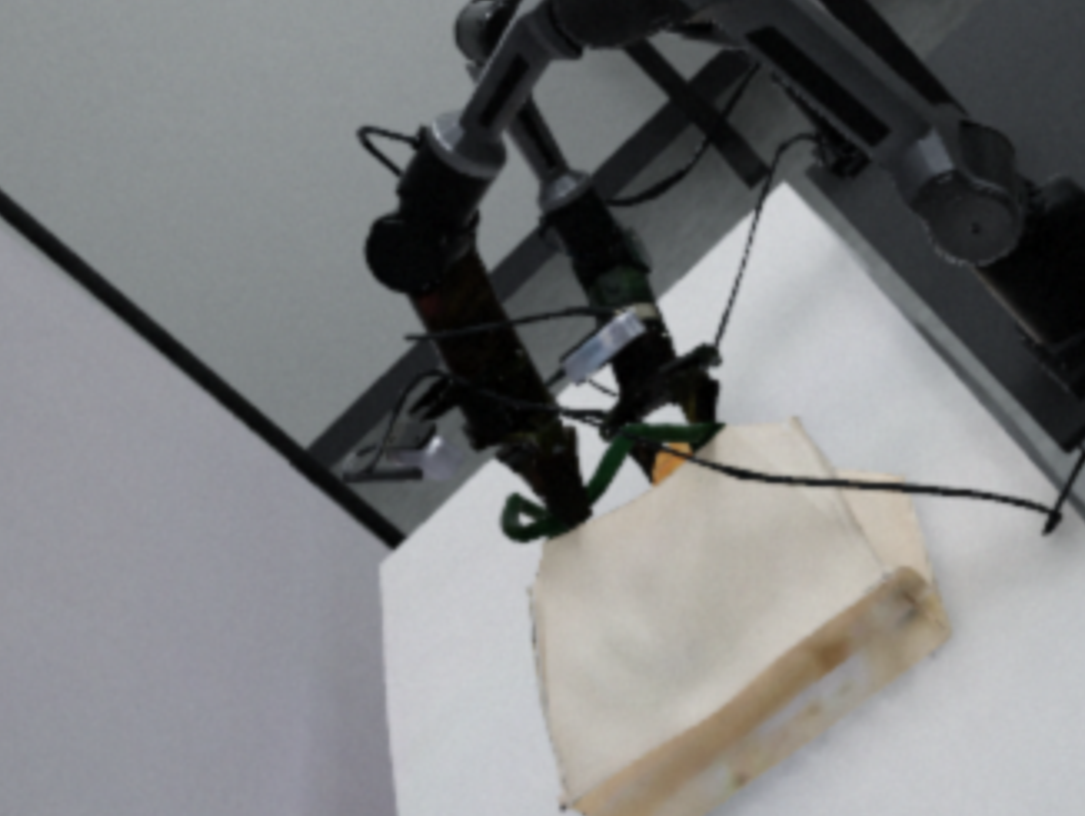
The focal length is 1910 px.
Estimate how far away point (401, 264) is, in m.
1.32
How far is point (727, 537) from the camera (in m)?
1.48
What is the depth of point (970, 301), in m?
1.53
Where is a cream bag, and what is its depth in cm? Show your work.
Pixel: (743, 581)
Endpoints: (536, 680), (941, 595)
Size in pixels = sqrt((941 - 536)^2 + (680 - 595)^2) = 414 px
Real size ≈ 32.2 cm
Depth = focal length * real size / size in pixels = 1910 * 32.2 / 414 = 148.6 cm
